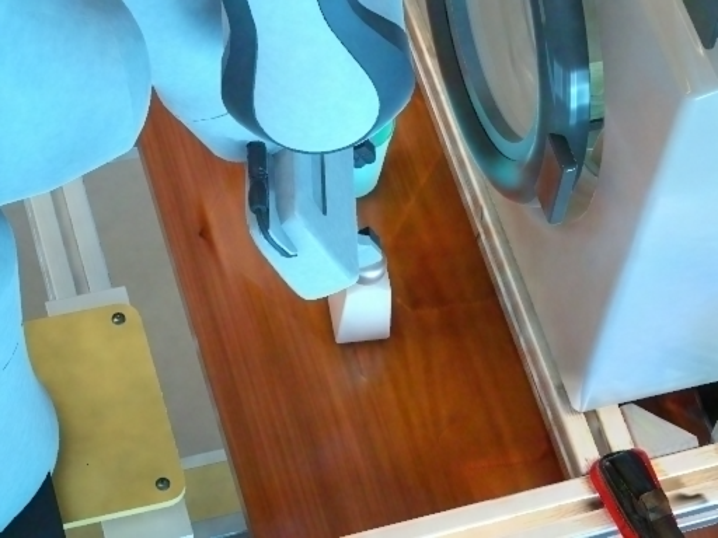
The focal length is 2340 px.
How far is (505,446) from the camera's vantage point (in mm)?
1499

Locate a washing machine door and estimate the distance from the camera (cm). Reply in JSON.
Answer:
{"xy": [502, 79], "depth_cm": 144.6}

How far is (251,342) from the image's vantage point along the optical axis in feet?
5.000

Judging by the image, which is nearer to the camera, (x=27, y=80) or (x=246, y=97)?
(x=27, y=80)

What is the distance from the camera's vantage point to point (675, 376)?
1459 mm

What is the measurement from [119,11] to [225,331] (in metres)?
0.442

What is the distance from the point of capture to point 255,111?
1194 mm

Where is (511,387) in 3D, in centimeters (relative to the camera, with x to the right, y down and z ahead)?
(9.9, 7.7, 152.2)

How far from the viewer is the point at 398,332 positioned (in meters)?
1.537

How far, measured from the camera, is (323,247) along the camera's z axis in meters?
1.331

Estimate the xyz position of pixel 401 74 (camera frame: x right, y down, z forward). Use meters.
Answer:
(0.022, -0.099, 1.194)

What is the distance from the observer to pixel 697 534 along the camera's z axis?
1.476 m

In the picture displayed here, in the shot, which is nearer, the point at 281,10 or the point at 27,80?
the point at 27,80

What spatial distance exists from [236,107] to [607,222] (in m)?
0.247

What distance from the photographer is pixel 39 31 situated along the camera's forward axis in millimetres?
1073

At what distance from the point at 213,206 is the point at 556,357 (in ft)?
0.862

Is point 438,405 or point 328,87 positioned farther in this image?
point 438,405

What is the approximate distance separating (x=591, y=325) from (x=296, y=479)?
0.716 ft
